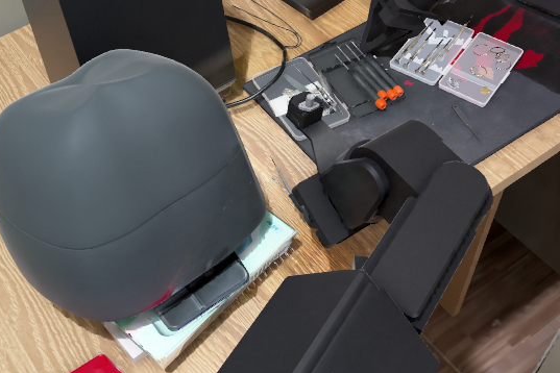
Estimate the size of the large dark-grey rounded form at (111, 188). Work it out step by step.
Actual span ≈ 23.9 cm
Opposite edges: (6, 245), (234, 123)
Apparent span = √((234 − 6)² + (245 − 123)²) = 259 px
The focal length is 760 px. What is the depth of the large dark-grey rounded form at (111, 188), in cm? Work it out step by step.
Distance from the camera = focal length × actual span ÷ apparent span = 760 × 23.9 ÷ 259 = 70.1 cm
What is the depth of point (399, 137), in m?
0.619
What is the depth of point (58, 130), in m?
0.620
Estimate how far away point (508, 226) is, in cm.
172.8
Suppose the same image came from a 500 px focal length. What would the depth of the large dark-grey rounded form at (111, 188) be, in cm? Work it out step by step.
Distance from the camera = focal length × actual span ÷ apparent span = 500 × 23.9 ÷ 259 = 46.1 cm
